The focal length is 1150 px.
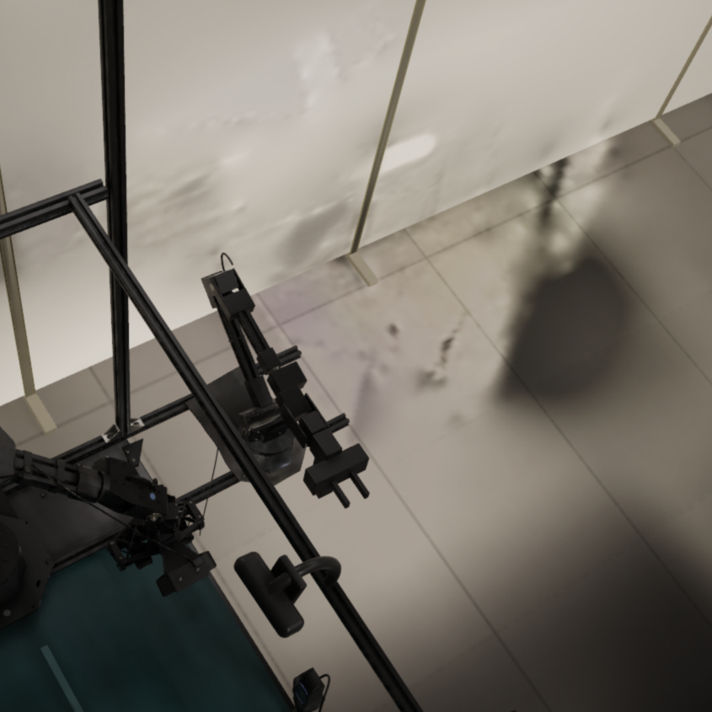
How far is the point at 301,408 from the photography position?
184.7 cm

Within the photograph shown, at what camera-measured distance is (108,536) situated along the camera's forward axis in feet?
6.415

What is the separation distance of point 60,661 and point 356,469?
0.572 metres

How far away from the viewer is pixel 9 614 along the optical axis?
6.028ft

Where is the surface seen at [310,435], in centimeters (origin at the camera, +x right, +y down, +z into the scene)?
(-7.2, 12.5, 180.9)

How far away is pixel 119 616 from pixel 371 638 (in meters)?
0.814

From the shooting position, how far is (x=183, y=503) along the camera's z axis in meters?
1.835

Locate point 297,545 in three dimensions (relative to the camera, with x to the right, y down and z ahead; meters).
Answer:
(-0.065, 0.208, 1.251)

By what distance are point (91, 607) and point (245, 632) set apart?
0.847ft

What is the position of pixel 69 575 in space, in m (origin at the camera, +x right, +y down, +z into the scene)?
(-0.479, 0.368, 1.922)

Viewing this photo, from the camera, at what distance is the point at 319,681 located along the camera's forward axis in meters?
1.648

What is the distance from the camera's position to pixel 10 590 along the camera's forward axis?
71.85 inches

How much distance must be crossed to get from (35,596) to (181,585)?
291 millimetres

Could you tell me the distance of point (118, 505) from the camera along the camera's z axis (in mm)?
1679

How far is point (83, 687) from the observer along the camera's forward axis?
1831 mm

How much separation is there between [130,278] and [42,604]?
2.436 feet

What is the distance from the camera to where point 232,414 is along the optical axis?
2.048 meters
